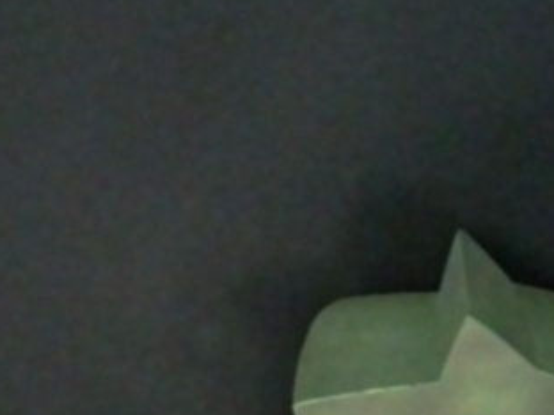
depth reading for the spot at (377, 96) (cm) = 19.3
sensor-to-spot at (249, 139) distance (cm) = 19.5
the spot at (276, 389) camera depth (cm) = 21.9
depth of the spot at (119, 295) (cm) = 20.8
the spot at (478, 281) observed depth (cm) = 18.2
